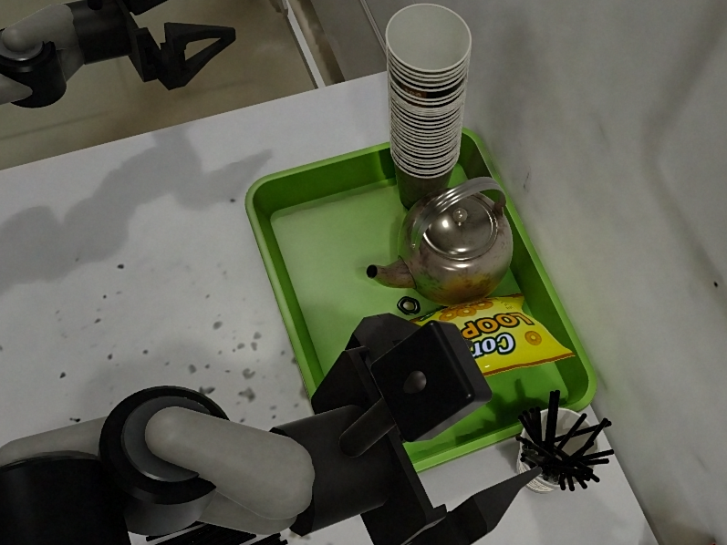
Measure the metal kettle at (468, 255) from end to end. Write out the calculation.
Real span ~ 11.9 cm
Edges: (408, 211), (502, 279)
Span in the image = sqrt((502 - 408)**2 + (279 - 211)**2) = 116 px
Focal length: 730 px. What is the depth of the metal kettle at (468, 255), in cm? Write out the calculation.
Distance from the camera = focal length * real span / span in the image = 730 * 11.9 / 116 = 74.9 cm
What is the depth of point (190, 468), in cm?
32.0
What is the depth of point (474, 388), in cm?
31.3
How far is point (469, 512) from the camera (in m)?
0.38
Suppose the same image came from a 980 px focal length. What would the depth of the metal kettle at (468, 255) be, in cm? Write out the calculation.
Distance from the camera = focal length * real span / span in the image = 980 * 11.9 / 116 = 100.5 cm
